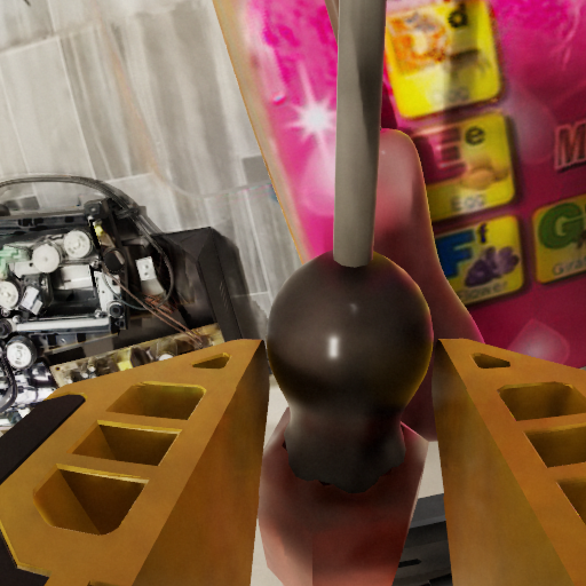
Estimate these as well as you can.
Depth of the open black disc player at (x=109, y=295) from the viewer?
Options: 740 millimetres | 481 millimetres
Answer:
481 millimetres
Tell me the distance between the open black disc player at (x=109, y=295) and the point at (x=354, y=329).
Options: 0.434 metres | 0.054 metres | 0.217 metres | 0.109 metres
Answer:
0.434 metres
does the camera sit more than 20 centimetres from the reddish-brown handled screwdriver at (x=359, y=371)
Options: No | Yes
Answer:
No
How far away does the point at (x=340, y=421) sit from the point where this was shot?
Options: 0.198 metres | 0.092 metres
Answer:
0.092 metres
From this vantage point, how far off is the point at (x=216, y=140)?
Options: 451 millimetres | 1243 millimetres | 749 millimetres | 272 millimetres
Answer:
451 millimetres
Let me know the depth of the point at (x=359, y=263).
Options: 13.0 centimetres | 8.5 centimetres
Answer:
8.5 centimetres
